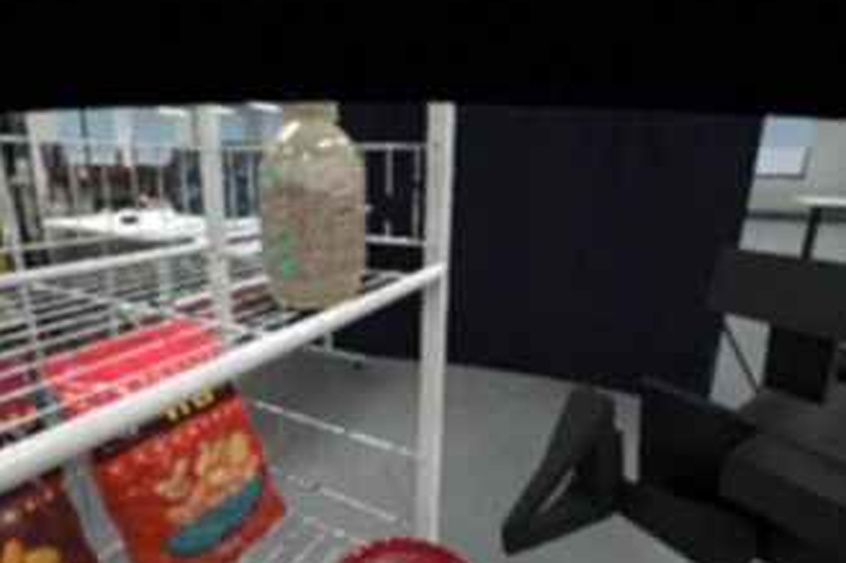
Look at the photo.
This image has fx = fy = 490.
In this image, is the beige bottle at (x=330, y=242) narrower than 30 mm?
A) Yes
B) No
B) No
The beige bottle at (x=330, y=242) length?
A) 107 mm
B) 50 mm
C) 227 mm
A) 107 mm
